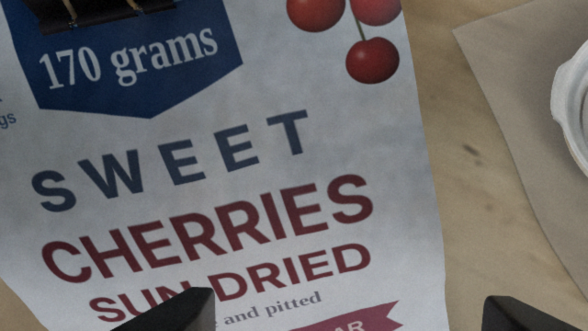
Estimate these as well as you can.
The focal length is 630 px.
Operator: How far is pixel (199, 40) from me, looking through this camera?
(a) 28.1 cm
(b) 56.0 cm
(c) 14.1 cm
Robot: (c)
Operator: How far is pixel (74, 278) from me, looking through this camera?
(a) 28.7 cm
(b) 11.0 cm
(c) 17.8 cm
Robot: (c)
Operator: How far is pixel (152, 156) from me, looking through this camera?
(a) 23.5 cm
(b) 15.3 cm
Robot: (b)
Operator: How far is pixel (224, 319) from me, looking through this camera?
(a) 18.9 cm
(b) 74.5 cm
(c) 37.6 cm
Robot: (a)
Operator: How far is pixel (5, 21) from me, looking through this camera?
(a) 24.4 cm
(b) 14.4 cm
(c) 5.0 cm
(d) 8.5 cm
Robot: (b)
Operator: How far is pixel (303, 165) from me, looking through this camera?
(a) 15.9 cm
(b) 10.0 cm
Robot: (a)
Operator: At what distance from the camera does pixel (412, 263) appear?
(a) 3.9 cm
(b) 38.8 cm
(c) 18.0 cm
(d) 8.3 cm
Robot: (c)
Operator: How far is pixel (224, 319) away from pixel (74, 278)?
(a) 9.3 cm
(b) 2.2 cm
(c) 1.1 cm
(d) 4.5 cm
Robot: (d)
